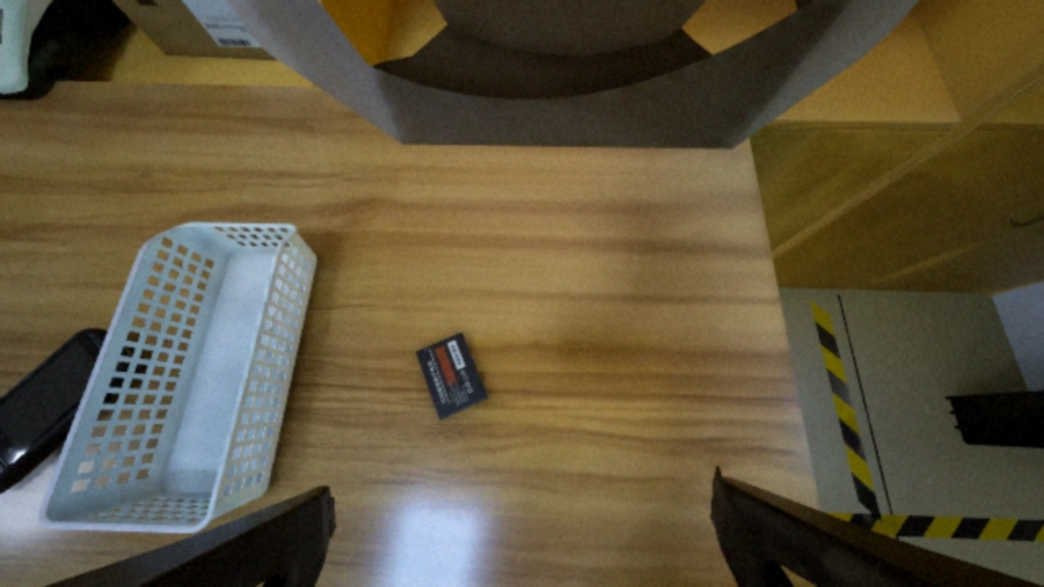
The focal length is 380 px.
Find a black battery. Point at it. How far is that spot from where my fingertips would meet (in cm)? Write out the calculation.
Where the fingertips would meet: pixel (525, 504), depth ≈ 9.3 cm
Black battery: pixel (436, 361), depth ≈ 37.7 cm
Ahead = object depth − fingertip depth = 37.7 − 9.3 = 28.4 cm
Right of the fingertips ≈ -8.6 cm
Down from the fingertips ≈ 1.5 cm
Distance = √(ahead² + right² + down²) = √(28.4² + (-8.6)² + 1.5²) = 29.7 cm
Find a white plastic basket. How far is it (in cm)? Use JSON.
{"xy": [237, 351], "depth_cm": 38.8}
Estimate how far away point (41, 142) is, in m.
0.478
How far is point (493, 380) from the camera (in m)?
0.379
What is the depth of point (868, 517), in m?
0.997
